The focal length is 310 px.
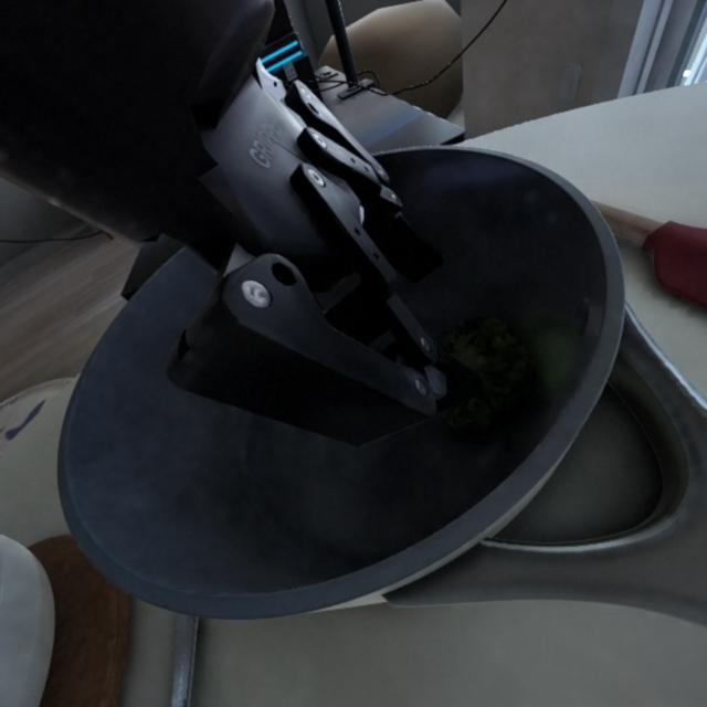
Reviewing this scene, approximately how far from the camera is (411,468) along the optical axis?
0.17 meters

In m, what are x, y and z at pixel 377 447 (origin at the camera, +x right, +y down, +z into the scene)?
(0.014, 0.055, 0.179)

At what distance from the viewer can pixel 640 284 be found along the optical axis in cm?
20.4

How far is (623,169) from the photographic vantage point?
0.904 feet

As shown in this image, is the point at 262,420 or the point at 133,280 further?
the point at 133,280

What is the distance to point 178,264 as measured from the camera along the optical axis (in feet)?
0.57

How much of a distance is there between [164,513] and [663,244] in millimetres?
318

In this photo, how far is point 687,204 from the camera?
23.0 cm

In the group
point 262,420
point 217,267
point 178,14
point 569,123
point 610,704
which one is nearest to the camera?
point 178,14

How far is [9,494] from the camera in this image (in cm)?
28.4

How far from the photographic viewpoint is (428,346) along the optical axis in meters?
0.09

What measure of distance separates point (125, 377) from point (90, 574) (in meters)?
0.15

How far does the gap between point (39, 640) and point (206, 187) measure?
0.23 metres

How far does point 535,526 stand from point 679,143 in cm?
39.2

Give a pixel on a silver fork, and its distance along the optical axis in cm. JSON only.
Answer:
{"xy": [183, 673], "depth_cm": 15.0}

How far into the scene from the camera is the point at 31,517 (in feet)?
0.84

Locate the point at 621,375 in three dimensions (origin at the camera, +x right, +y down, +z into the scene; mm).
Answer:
(65, 5, 75)

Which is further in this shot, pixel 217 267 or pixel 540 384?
pixel 540 384
